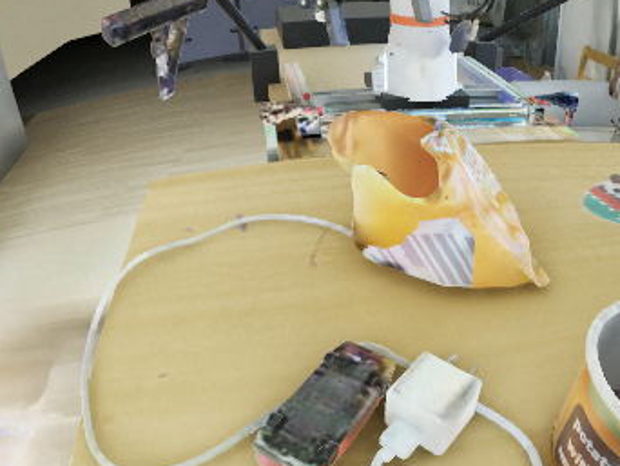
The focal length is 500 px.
estimated depth of the surface at <75, 376> (metres) = 1.553
estimated depth of the white cable at <403, 443> (metres) = 0.187
estimated depth of the black toy car at <310, 446> (metres) = 0.182
